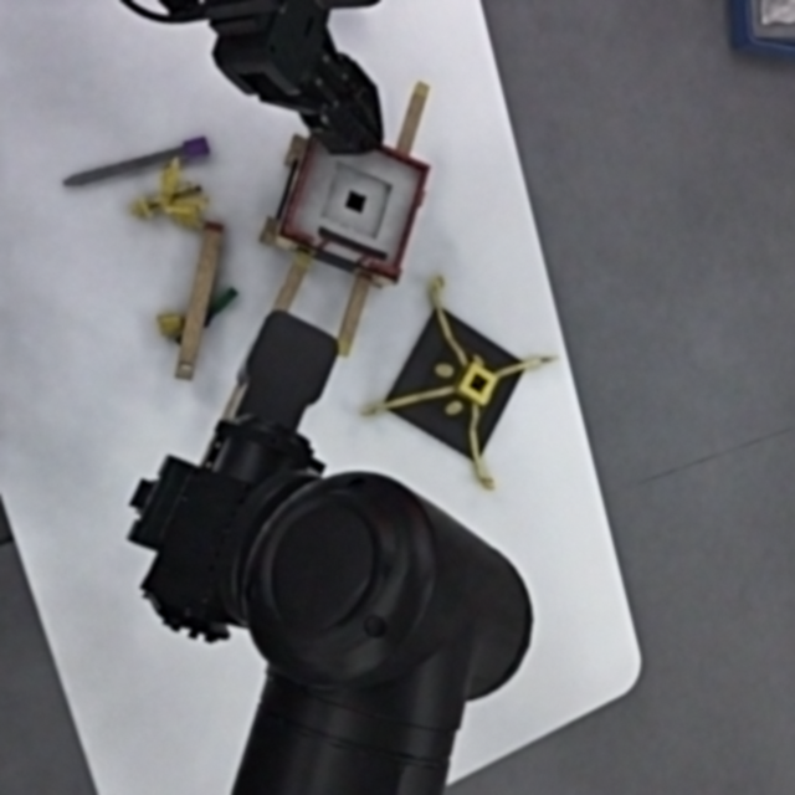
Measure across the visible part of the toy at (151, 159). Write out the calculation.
True size ≈ 13.5 cm
Endpoints: (63, 183), (208, 145)
Size in pixels = √((208 - 63)² + (183 - 145)²) = 150 px
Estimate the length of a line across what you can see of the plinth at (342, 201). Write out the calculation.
True size ≈ 11.5 cm
Endpoints: (292, 185), (413, 224)
Size in pixels = √((413 - 292)² + (224 - 185)²) = 127 px
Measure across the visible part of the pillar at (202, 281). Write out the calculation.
True size ≈ 15.5 cm
Endpoints: (182, 380), (215, 222)
Size in pixels = √((215 - 182)² + (380 - 222)²) = 161 px
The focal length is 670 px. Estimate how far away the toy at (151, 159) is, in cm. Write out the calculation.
Depth = focal length × true size / size in pixels = 670 × 13.5 / 150 = 60.3 cm
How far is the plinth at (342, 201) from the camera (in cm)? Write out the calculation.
Depth = focal length × true size / size in pixels = 670 × 11.5 / 127 = 60.7 cm
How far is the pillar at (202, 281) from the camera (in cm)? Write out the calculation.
Depth = focal length × true size / size in pixels = 670 × 15.5 / 161 = 64.5 cm
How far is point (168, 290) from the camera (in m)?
0.645
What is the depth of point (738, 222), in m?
1.927
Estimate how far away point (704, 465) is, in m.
1.873
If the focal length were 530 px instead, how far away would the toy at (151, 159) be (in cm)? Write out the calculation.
Depth = focal length × true size / size in pixels = 530 × 13.5 / 150 = 47.7 cm
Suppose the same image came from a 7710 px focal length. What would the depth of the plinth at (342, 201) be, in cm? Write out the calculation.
Depth = focal length × true size / size in pixels = 7710 × 11.5 / 127 = 698.1 cm
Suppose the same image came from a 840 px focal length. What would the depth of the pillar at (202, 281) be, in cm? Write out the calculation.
Depth = focal length × true size / size in pixels = 840 × 15.5 / 161 = 80.9 cm
